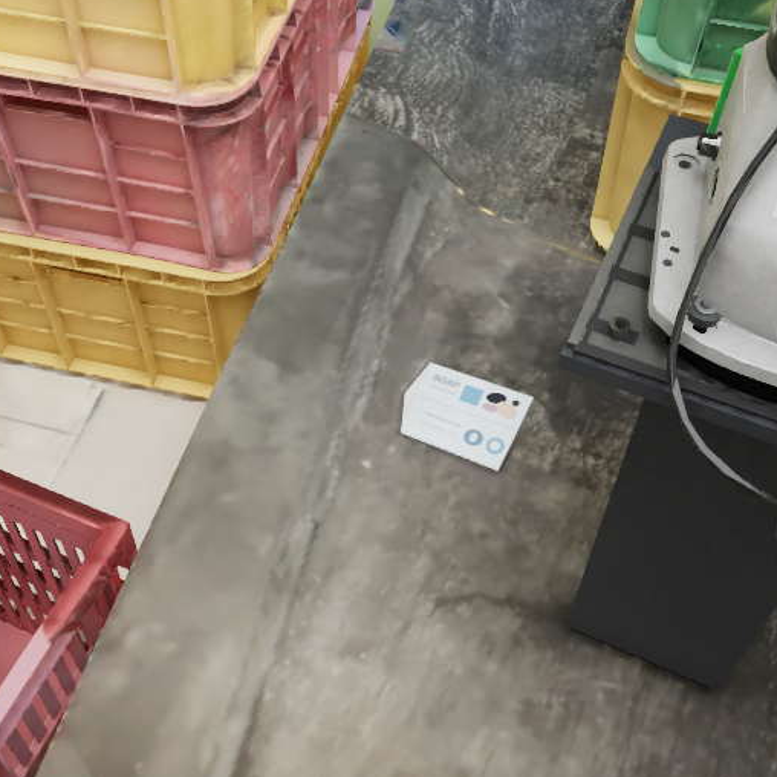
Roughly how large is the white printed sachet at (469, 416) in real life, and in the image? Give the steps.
Actual size ≈ 11.9 cm
Edges: (405, 391), (515, 434)
Apparent size = √((515 − 405)² + (434 − 391)²) = 118 px
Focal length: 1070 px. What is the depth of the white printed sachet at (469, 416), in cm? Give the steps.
Distance = focal length × actual size ÷ apparent size = 1070 × 11.9 ÷ 118 = 107.9 cm
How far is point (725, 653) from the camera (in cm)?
83.4
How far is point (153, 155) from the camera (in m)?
1.134
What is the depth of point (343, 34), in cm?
149.1
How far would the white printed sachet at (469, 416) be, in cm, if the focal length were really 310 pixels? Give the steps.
Distance = focal length × actual size ÷ apparent size = 310 × 11.9 ÷ 118 = 31.3 cm
